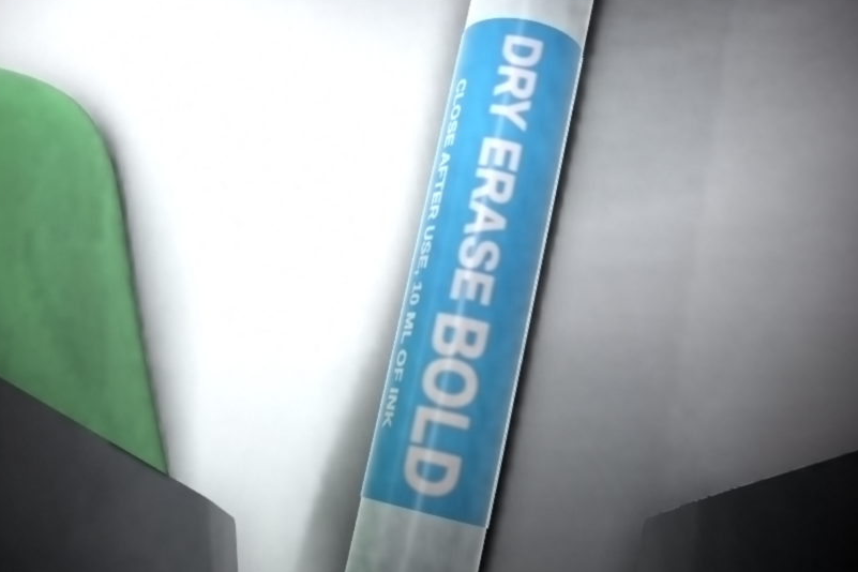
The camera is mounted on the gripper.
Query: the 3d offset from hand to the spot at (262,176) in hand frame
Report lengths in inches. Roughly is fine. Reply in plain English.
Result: Expressed in the hand's own frame, the displacement to the spot at (262,176) is 1 inch left, 1 inch up and 2 inches forward.
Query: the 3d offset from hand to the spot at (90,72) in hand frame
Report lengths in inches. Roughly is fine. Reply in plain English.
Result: Expressed in the hand's own frame, the displacement to the spot at (90,72) is 2 inches left, 1 inch up and 3 inches forward.
